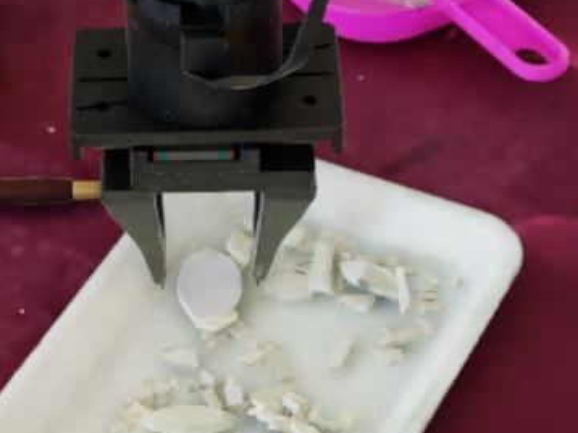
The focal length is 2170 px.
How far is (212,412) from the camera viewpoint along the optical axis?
2.726ft

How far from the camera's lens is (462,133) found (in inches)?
38.32

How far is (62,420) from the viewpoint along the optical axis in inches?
33.01

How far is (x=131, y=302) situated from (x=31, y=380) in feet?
0.212

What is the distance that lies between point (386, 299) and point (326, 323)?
2.8 centimetres

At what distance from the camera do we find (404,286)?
34.71 inches

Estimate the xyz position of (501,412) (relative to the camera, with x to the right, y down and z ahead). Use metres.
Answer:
(0.083, 0.076, 0.849)

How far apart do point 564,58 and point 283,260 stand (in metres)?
0.164

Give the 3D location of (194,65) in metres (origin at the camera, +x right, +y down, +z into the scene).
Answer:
(-0.033, -0.053, 0.763)

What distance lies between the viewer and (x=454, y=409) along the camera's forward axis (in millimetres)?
851

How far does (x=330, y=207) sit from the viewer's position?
0.918 metres

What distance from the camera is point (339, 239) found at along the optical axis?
35.93 inches

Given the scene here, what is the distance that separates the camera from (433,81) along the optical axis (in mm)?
1001

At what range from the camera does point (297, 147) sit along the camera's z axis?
808mm

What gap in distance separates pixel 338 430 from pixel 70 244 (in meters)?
0.156

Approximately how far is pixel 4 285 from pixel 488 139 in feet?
0.745

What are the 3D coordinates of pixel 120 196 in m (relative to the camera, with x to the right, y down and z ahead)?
(-0.063, -0.007, 0.804)

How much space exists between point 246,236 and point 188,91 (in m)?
0.142

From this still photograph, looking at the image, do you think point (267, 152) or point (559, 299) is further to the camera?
point (559, 299)

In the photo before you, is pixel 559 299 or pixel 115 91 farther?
pixel 559 299
